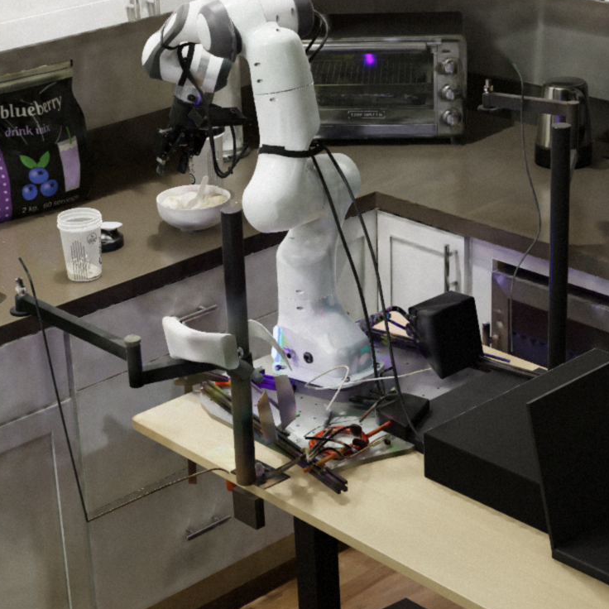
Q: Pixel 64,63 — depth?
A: 3.69 m
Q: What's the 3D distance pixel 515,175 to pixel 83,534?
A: 1.32 m
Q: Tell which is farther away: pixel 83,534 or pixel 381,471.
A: pixel 83,534
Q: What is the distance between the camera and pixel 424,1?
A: 4.38 m
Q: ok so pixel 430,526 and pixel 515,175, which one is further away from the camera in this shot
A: pixel 515,175
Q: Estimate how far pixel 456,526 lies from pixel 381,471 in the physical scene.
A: 0.22 m
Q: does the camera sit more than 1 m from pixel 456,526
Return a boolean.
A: true
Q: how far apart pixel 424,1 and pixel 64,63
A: 1.15 m
